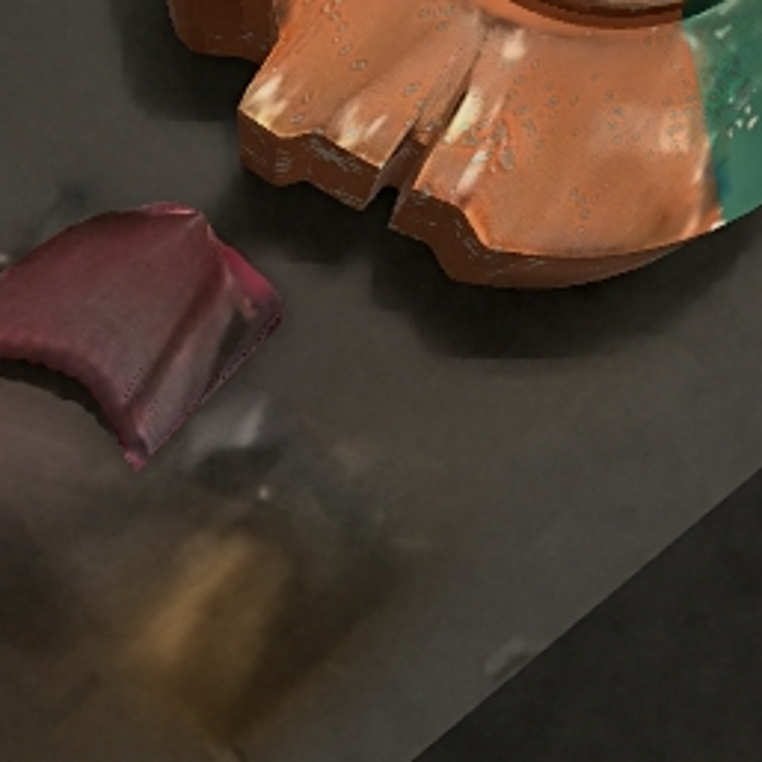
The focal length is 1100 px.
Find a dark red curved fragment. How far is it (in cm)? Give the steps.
Location: (155, 342)
Edges: (20, 261), (179, 426)
Size in pixels = √((179 − 20)² + (426 − 261)²) = 229 px
True size ≈ 15.7 cm
Depth = focal length × true size / size in pixels = 1100 × 15.7 / 229 = 75.4 cm
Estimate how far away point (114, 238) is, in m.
0.745
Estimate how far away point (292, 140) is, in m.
0.712
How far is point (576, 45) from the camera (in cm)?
68.6
